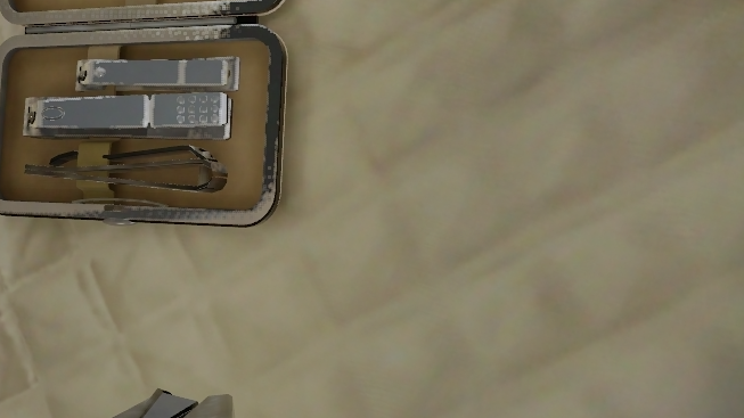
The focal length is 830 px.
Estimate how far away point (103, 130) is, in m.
0.261
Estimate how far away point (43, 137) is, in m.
0.274
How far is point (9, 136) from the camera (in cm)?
27.9
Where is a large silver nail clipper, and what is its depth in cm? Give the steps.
Pixel: (70, 114)
Endpoints: (128, 95), (128, 138)
Size in the image = 138 - 95 = 43 px
Actual size ≈ 1.4 cm
Distance from the camera = focal length × actual size / size in the image = 830 × 1.4 / 43 = 27.0 cm
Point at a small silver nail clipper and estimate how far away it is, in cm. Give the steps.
Pixel: (189, 76)
Endpoints: (76, 75), (240, 73)
Size in the image = √((240 - 76)² + (75 - 73)²) = 164 px
Actual size ≈ 5.4 cm
Distance from the camera = focal length × actual size / size in the image = 830 × 5.4 / 164 = 27.3 cm
